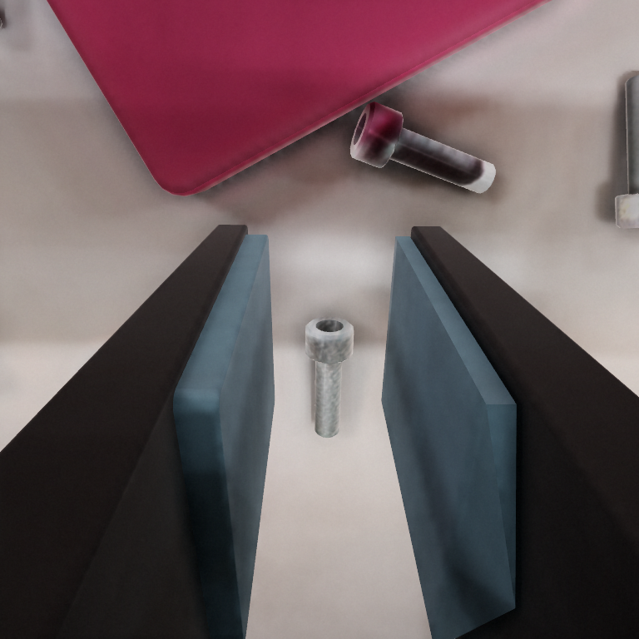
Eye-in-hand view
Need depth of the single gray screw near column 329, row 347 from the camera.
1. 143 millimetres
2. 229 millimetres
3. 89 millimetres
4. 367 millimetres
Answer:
3
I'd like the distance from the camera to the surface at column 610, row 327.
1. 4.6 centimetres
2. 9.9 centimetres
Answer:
2
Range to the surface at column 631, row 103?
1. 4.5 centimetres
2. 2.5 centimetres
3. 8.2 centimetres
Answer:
3
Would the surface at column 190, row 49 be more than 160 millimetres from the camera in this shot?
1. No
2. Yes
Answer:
1
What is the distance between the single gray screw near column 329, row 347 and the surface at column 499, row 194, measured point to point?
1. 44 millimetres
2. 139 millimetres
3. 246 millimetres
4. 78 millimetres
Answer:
1
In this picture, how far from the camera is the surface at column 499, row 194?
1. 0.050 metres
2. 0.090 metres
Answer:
2
